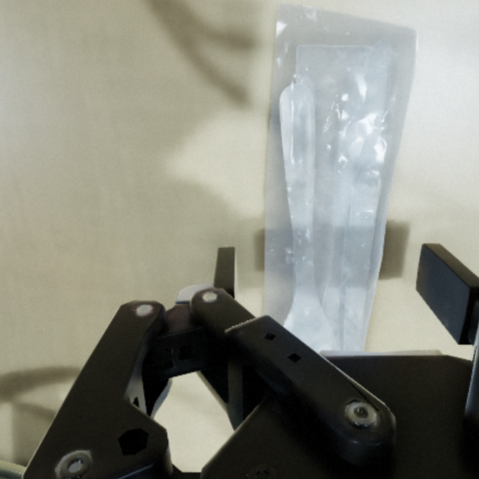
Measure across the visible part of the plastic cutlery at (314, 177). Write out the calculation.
Physical size ≈ 5.1 cm
Edge pixels: (266, 174), (391, 184)
Size in the image = √((391 − 266)² + (184 − 174)²) = 125 px
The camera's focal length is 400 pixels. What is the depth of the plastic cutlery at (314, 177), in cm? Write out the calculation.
Distance = focal length × physical size / size in the image = 400 × 5.1 / 125 = 16.3 cm
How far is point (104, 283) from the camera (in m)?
0.19
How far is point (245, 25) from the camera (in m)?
0.15
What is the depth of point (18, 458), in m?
0.23
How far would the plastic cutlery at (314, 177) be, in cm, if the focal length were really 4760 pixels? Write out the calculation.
Distance = focal length × physical size / size in the image = 4760 × 5.1 / 125 = 194.2 cm
